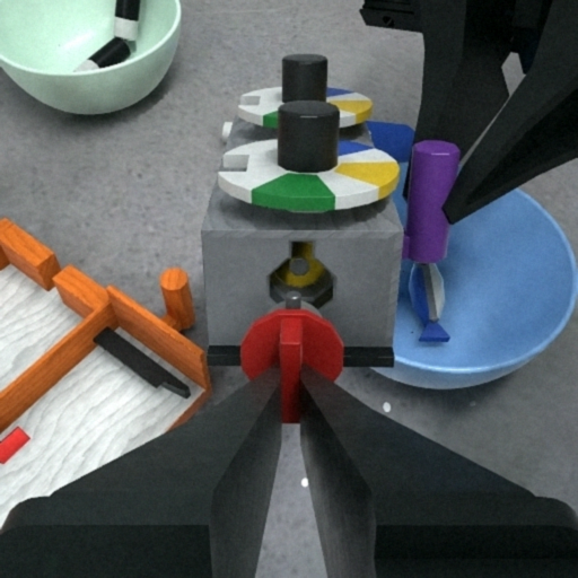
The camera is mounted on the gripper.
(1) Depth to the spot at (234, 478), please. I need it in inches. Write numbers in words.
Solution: four inches
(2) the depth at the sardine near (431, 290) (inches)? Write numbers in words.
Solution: fourteen inches
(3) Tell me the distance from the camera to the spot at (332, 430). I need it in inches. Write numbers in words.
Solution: five inches
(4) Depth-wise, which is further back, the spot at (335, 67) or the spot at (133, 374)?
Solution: the spot at (335, 67)
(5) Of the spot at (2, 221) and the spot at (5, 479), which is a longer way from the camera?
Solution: the spot at (2, 221)
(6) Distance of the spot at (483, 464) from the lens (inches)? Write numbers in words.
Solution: twelve inches
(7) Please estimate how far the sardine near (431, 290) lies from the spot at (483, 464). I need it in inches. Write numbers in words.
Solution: four inches
